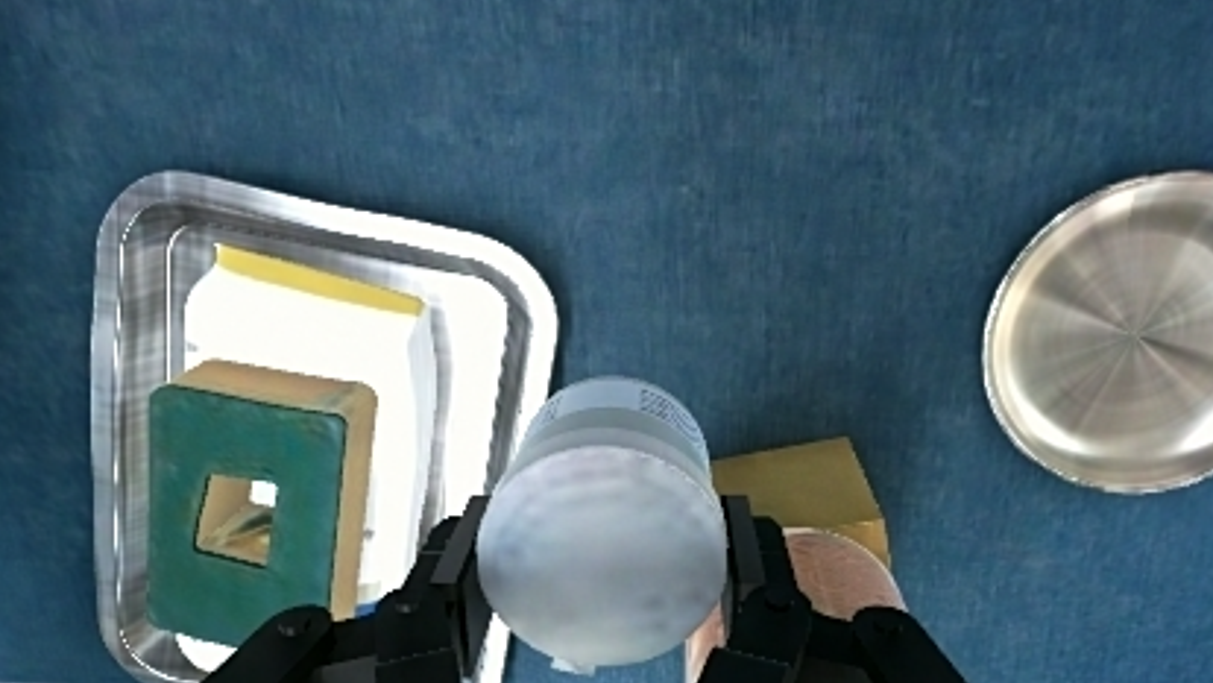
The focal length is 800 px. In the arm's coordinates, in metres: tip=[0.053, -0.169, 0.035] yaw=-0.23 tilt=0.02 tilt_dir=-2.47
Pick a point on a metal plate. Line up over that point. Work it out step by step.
Metal plate: at (1091, 388)
Going straight down, the gripper lands at: (617, 484)
Offset right in the picture ≈ 0.192 m
Offset up in the picture ≈ -0.027 m, ignoring height (the point only appears above the landing spot because of the viewpoint)
Picture right, in the arm's axes = (cos(yaw), sin(yaw)) = (cos(-0.23), sin(-0.23)) = (0.974, -0.228)
Picture up, in the arm's axes = (-sin(yaw), cos(yaw)) = (0.228, 0.974)
Move = offset right × picture right + offset up × picture up = 0.192 × (0.974, -0.228) + (-0.027) × (0.228, 0.974) = (0.181, -0.070) m
Target = tip + move = (0.053, -0.169) + (0.181, -0.070) = (0.234, -0.239) m
Distance to move = √(0.181² + (-0.070)²) = 0.194 m
Lined up before moving (within 0.02 m)? 0.194 ≥ 0.02, so no
